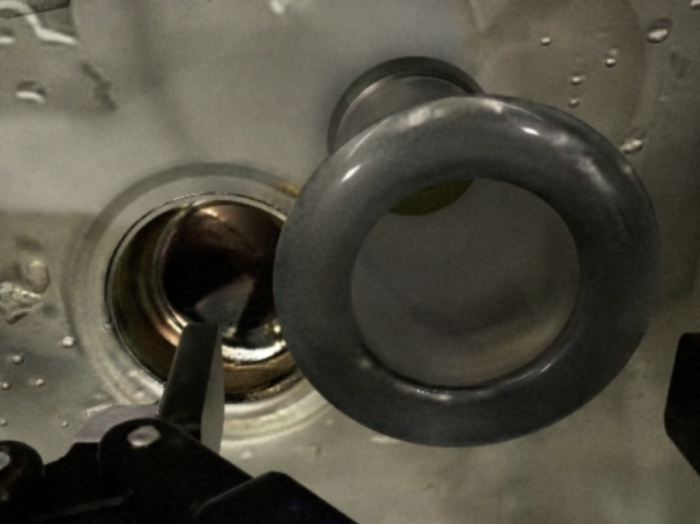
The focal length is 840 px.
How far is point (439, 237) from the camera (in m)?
0.28
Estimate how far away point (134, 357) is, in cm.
34.7
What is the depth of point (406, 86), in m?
0.26
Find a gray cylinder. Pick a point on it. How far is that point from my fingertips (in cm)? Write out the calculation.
Where the fingertips would meet: at (435, 342), depth ≈ 17.2 cm
Gray cylinder: at (490, 333), depth ≈ 21.1 cm
Forward = object depth − fingertip depth = 21.1 − 17.2 = 3.9 cm
Right of the fingertips ≈ 2.0 cm
Down from the fingertips ≈ 0.1 cm
Total distance = √(forward² + right² + down²) = √(3.9² + 2.0² + 0.1²) = 4.4 cm
